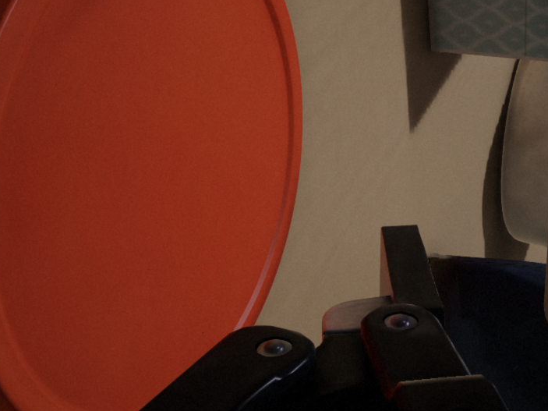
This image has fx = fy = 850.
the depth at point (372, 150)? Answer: 40.4 cm.
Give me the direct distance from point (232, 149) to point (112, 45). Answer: 6.8 cm.
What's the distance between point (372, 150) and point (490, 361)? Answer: 16.6 cm.
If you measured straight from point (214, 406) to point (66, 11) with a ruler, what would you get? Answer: 12.4 cm.
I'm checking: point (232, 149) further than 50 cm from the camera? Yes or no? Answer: No.
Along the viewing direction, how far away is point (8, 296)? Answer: 19.7 cm.
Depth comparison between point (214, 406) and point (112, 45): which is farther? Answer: Point (112, 45).
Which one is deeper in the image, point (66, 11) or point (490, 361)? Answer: Point (490, 361).
